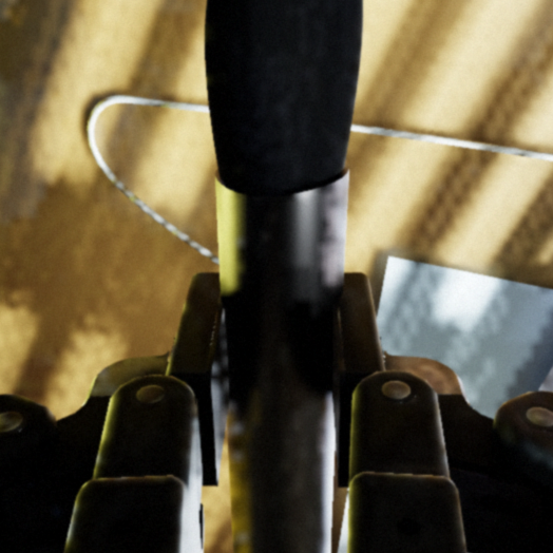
Estimate how far from the lens the surface at (3, 442) is. Round it. Answer: 10 centimeters.
What's the camera's distance to the spatula at pixel (266, 212)? Round it. Answer: 12 centimeters.
Tell me the distance from the viewpoint to the surface at (388, 98). Round it. Answer: 23 centimeters.
